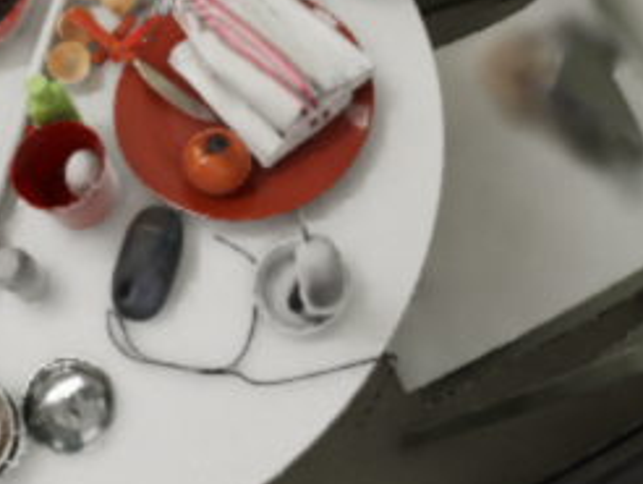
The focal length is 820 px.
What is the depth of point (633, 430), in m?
1.172
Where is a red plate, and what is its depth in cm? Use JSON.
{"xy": [145, 132], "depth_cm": 81.0}
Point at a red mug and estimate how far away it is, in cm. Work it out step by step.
Pixel: (43, 176)
Opposite edges: (65, 120), (65, 227)
Size in pixels = 227 − 120 = 107 px
True size ≈ 10.2 cm
Distance = focal length × true size ÷ size in pixels = 820 × 10.2 ÷ 107 = 78.2 cm
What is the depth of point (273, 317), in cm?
72.4
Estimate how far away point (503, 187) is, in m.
1.032
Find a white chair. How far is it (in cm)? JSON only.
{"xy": [602, 132], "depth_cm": 102.6}
